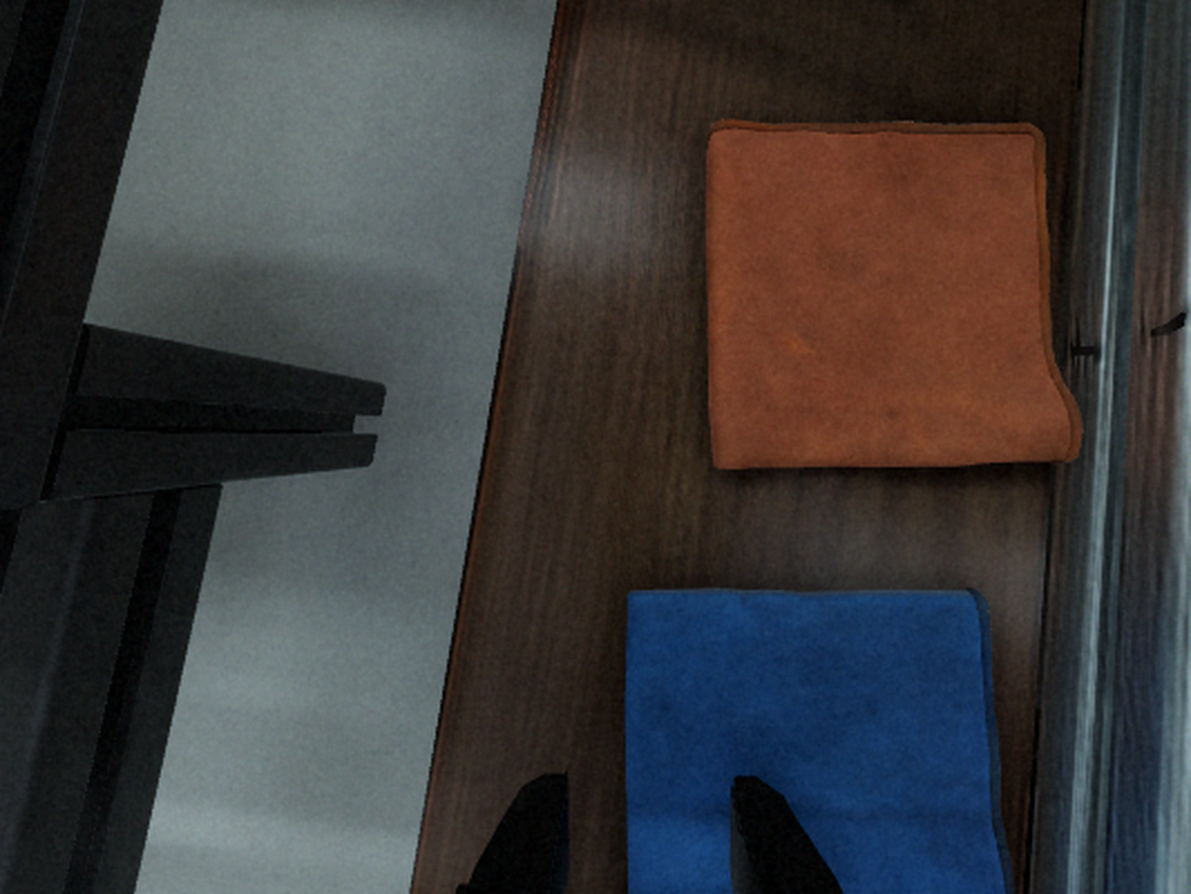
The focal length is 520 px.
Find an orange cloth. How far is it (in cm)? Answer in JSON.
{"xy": [879, 352], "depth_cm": 15.4}
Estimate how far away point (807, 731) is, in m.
0.141
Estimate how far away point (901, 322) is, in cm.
15.4
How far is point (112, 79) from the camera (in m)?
0.113
